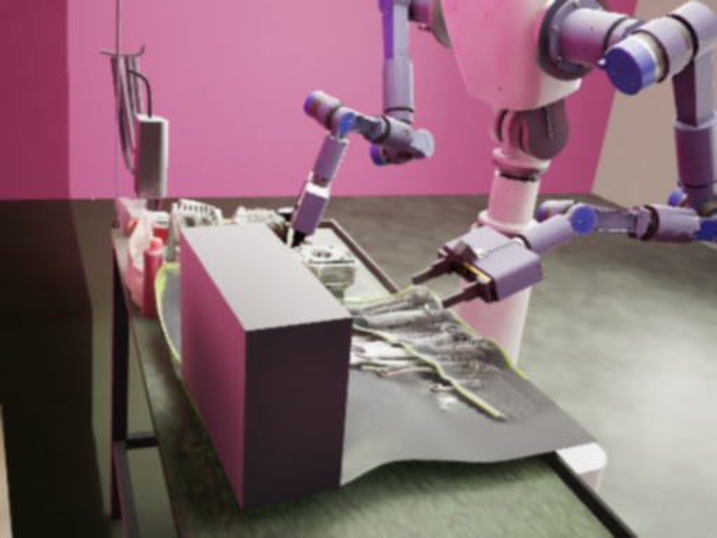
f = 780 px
Q: What's the z-distance of the open-ended wrench located at x=354, y=359 from the camera?
A. 1.9ft B. 3.8ft
A: B. 3.8ft
Q: Camera-to-wrench roll located at x=448, y=423 range?
A. 6.0ft B. 3.5ft
A: B. 3.5ft
Q: What's the range from the camera to the surface at x=472, y=10?
A. 8.3ft B. 1.9ft C. 3.1ft D. 5.0ft
A: D. 5.0ft
Q: Checking: how far is the wrench roll located at x=448, y=423 from the surface at x=514, y=45?
A. 4.1ft B. 2.5ft
A: B. 2.5ft
